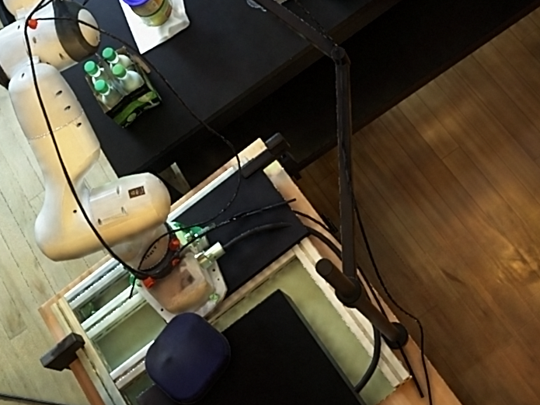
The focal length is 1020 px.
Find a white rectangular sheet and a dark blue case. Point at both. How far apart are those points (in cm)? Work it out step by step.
White rectangular sheet: pixel (145, 33), depth ≈ 237.9 cm
Dark blue case: pixel (181, 348), depth ≈ 194.2 cm
Gap in the image plane ≈ 64.3 cm
Depth gap = 237.9 − 194.2 = 43.7 cm
Total distance = √(gap in the image plane² + depth gap²) = √(64.3² + 43.7²) = 77.7 cm
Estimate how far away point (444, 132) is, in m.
2.834
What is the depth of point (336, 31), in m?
2.272
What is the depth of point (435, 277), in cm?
270.2
